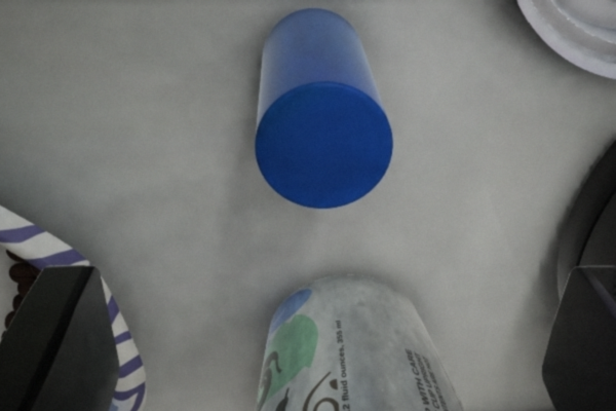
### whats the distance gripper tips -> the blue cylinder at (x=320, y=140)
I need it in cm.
4.6

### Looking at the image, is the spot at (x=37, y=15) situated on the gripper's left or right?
left

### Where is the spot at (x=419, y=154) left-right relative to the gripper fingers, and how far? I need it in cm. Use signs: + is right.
3.6

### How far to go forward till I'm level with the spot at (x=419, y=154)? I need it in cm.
10.7

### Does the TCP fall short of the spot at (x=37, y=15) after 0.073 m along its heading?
yep

